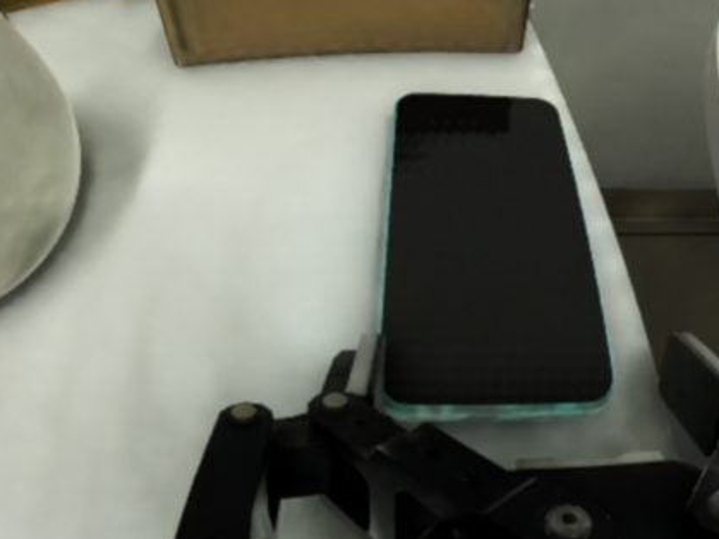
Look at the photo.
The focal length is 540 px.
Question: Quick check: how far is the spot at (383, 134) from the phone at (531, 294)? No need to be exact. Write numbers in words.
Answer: ten centimetres

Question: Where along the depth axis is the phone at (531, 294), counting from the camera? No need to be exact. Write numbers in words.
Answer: sixteen centimetres

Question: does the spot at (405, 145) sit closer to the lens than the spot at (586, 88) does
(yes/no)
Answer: yes

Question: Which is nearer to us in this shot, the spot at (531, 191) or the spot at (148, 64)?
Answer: the spot at (531, 191)

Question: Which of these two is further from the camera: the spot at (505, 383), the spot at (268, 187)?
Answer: the spot at (268, 187)

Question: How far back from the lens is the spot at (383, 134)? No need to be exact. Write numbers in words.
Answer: twenty-two centimetres

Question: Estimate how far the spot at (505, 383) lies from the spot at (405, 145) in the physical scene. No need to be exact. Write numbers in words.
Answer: ten centimetres

